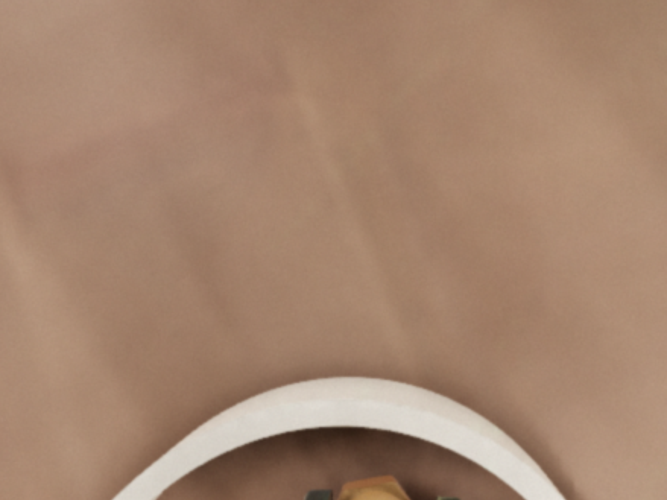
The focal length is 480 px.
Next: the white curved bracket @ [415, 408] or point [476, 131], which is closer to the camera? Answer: white curved bracket @ [415, 408]
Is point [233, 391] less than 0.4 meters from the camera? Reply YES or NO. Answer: YES
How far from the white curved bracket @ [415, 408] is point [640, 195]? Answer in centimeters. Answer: 10.2
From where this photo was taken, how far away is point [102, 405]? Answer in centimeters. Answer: 16.3
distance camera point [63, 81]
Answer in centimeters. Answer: 16.9
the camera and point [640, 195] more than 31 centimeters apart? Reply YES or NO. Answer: NO
